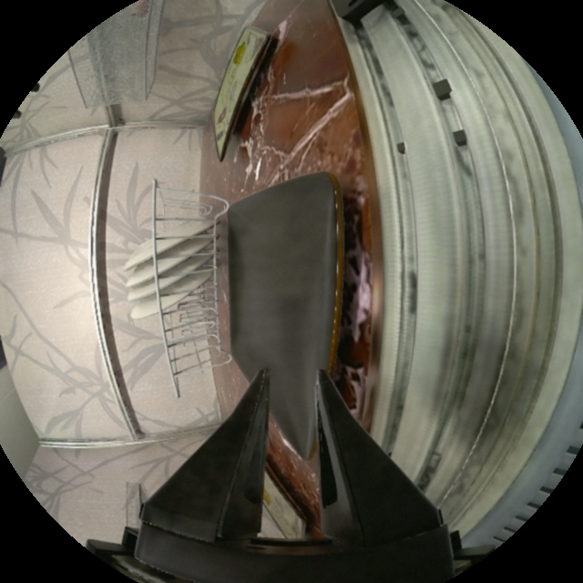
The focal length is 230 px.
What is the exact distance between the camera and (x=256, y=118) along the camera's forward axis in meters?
0.217

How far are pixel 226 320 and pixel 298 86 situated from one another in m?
0.378

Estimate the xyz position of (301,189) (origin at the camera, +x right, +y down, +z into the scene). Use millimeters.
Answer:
(6, -57, 120)

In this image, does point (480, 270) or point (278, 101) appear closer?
point (480, 270)

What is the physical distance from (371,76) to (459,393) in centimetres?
16.7

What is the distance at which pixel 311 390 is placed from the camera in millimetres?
145

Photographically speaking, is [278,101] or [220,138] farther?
[220,138]

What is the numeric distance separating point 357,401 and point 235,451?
3.75 inches

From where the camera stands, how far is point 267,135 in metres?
0.195

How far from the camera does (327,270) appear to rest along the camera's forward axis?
0.111 meters

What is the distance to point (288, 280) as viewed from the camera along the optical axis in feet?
0.548

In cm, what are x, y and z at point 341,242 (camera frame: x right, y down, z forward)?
(2.2, -2.2, 9.7)

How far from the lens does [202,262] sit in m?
0.326

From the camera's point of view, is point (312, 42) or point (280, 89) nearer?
point (312, 42)

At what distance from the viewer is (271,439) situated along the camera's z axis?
277mm

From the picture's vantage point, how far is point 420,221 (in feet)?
0.262

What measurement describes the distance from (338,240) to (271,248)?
97mm
